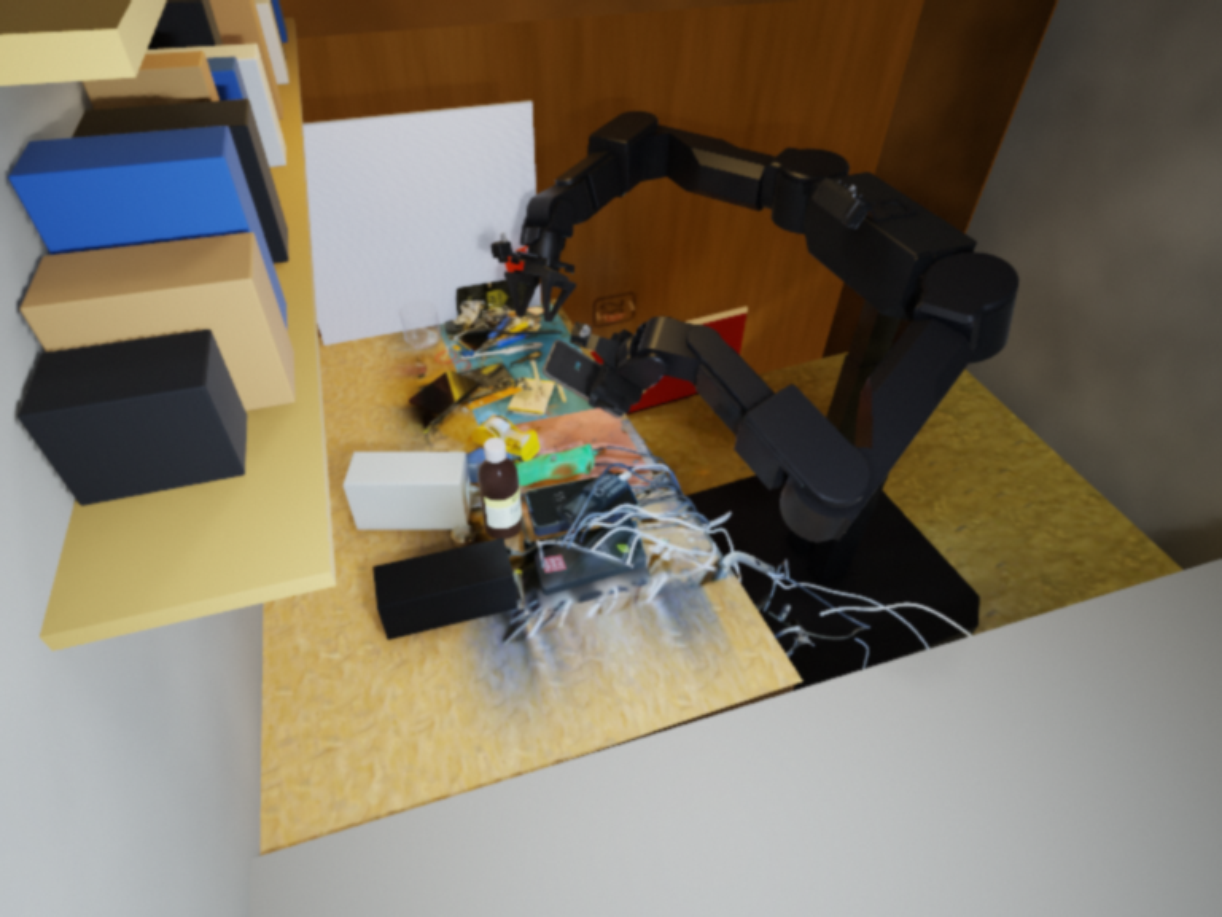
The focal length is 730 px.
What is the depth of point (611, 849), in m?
0.744
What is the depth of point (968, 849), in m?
0.754
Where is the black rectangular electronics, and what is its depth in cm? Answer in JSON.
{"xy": [541, 526], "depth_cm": 105.8}
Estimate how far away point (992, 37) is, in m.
2.138
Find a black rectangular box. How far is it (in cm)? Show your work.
Position in the image: (403, 600)
Opposite edges: (377, 604), (513, 573)
Size in pixels = √((513 - 377)² + (604 - 573)²) = 139 px
True size ≈ 16.9 cm
Depth = focal length · true size / size in pixels = 730 · 16.9 / 139 = 88.8 cm
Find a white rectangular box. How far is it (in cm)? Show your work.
Position in the image: (424, 505)
Opposite edges: (412, 452), (412, 530)
Size in pixels = 530 - 452 = 78 px
True size ≈ 11.7 cm
Depth = focal length · true size / size in pixels = 730 · 11.7 / 78 = 109.5 cm
